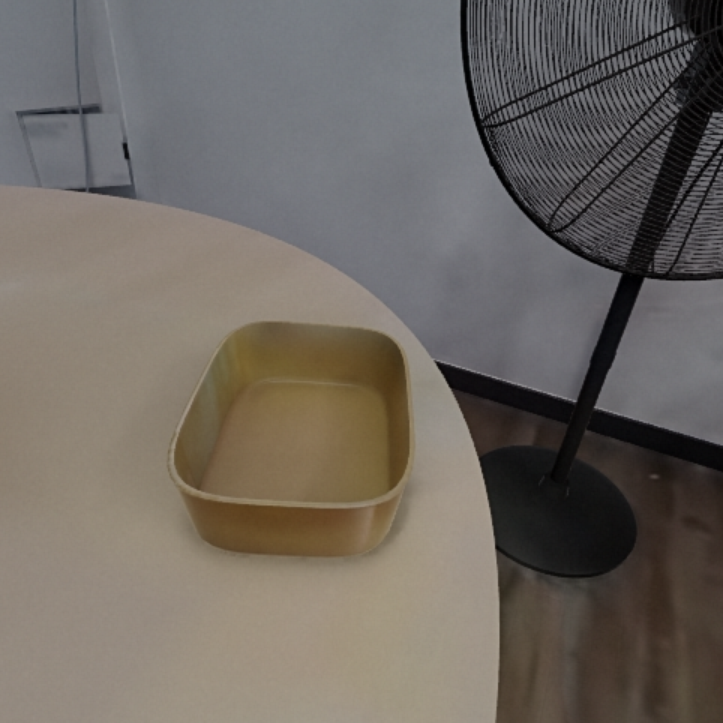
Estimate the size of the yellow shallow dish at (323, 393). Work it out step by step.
Physical size ≈ 12.1 cm
Edge pixels: (174, 430), (415, 448)
Size in pixels = sqrt((415 - 174)^2 + (448 - 430)^2) = 242 px
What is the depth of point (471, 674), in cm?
22.4
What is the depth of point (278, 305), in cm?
48.6
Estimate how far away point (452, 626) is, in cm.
24.1
